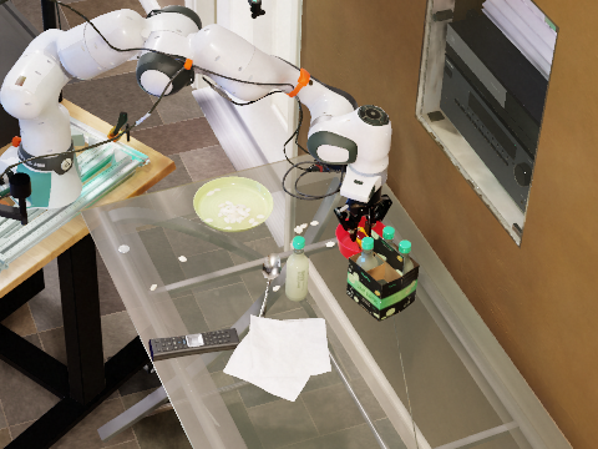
**Question:** Tell me the distance from the viewpoint to the bottle at (299,286). Roughly is fine.
**Answer:** 3.3 m

**Question:** How far is the metal spoon at (270,266) from me, looking through this camera? Roughly is fine.
**Answer:** 3.4 m

**Question:** What is the distance between the camera and the green plate at (207,208)? Roughly is fine.
**Answer:** 3.6 m

**Question:** Depth reading at pixel (79,57)? Roughly is fine.
**Answer:** 3.2 m

**Question:** What's the camera depth reading for the white paper at (303,351)? Roughly is fine.
**Answer:** 3.3 m

